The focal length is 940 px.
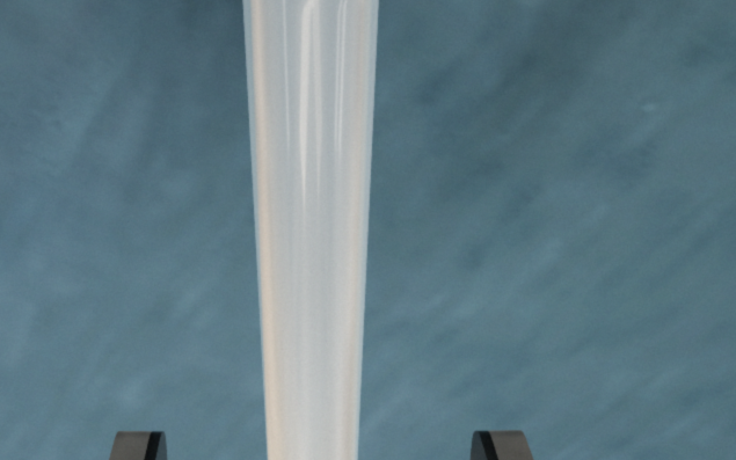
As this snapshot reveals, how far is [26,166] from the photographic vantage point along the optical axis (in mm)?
175

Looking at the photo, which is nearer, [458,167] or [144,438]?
[144,438]

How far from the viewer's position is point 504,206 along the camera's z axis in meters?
0.189

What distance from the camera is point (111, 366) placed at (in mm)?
214

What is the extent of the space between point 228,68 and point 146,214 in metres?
0.038

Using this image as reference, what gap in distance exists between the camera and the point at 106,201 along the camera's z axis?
182 millimetres

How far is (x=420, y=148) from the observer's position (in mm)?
178

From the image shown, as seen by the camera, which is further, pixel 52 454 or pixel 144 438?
pixel 52 454

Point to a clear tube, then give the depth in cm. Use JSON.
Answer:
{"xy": [322, 137], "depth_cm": 14.8}

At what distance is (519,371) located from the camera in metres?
0.223

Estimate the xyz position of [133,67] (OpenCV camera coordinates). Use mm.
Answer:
(-41, -29, 162)

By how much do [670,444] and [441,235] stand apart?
95 millimetres

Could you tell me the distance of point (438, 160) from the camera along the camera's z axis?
18.1 cm

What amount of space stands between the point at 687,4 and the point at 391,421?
0.397 ft

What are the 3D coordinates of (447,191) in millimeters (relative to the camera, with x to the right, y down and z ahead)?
(15, -8, 186)

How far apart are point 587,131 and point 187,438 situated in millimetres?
123

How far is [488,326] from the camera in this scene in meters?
0.213
